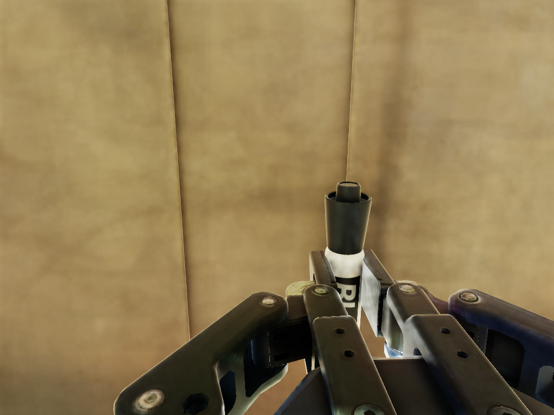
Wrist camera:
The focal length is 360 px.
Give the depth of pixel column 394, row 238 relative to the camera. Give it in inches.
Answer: 7.5
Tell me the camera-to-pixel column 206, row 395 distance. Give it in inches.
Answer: 3.1
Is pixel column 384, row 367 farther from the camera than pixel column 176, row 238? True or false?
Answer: False
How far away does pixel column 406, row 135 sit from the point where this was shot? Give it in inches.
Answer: 7.0
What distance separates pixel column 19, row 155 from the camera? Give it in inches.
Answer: 7.2
